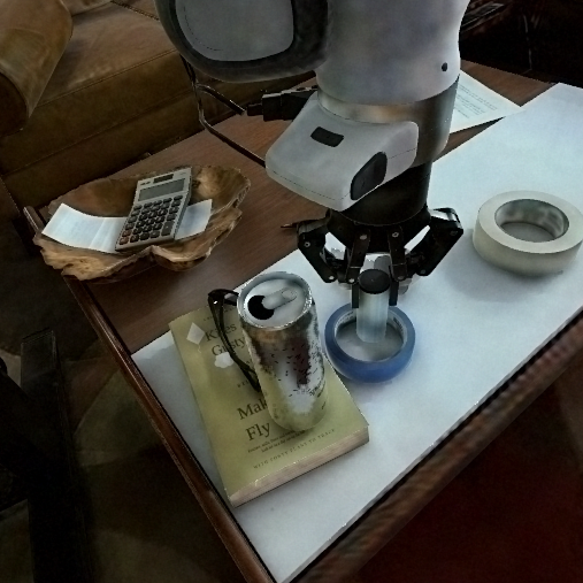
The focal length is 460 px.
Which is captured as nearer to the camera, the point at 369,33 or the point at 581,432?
the point at 369,33

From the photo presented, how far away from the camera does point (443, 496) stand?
0.790m

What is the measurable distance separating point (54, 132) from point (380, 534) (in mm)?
1163

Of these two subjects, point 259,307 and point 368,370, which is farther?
point 368,370

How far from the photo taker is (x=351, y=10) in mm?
233

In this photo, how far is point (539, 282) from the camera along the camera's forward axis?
55.3cm

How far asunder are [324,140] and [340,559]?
0.390m

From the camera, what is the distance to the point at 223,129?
0.885m

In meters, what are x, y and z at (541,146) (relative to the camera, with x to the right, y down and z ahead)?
(0.381, -0.223, 0.725)

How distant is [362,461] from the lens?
1.435ft

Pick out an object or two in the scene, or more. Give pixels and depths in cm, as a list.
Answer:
- wooden dish (219,184): 70.2 cm
- bolster cushion (18,29): 99.6 cm
- white paper slip (66,232): 65.7 cm
- speckled cylinder (280,348): 32.5 cm
- grey calculator (156,193): 68.8 cm

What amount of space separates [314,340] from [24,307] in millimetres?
1115

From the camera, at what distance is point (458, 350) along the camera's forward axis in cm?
50.5

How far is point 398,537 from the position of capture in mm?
756

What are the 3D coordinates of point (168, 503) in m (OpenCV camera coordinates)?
(-0.220, 0.376, 0.823)

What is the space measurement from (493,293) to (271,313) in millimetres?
334

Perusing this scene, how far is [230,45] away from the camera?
251mm

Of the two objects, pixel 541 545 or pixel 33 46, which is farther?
pixel 33 46
